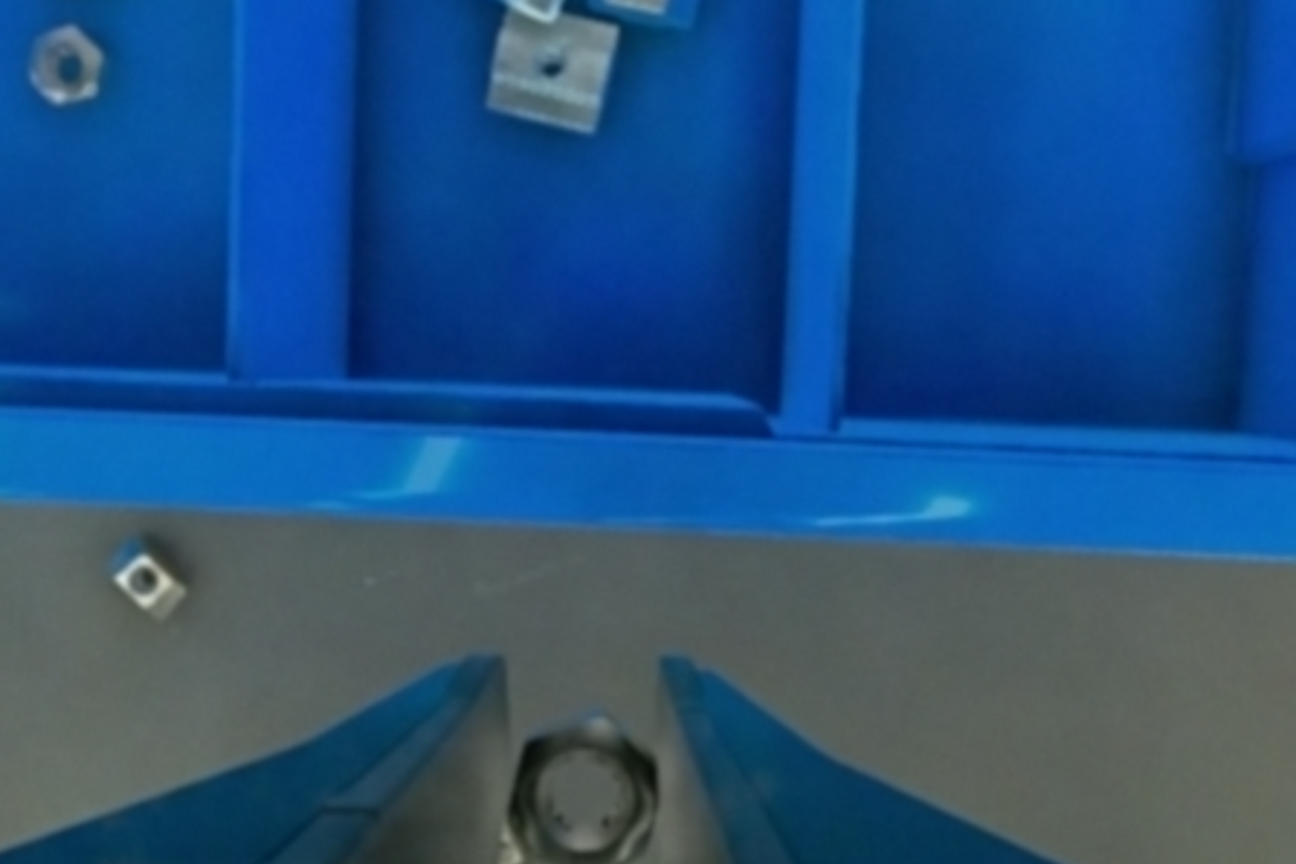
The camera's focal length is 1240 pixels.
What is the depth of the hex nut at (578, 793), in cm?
10.9
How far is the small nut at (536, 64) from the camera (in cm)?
21.6
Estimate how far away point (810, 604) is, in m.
0.234
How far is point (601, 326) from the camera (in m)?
0.226
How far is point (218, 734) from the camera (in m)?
0.238
